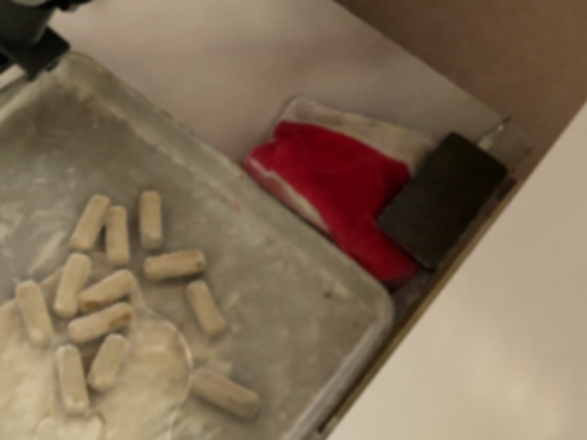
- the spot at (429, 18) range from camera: 169.8 centimetres.
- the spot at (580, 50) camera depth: 154.8 centimetres.
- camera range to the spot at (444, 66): 175.5 centimetres.
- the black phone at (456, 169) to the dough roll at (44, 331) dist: 42.9 centimetres.
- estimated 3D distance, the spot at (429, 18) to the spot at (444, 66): 10.3 centimetres.
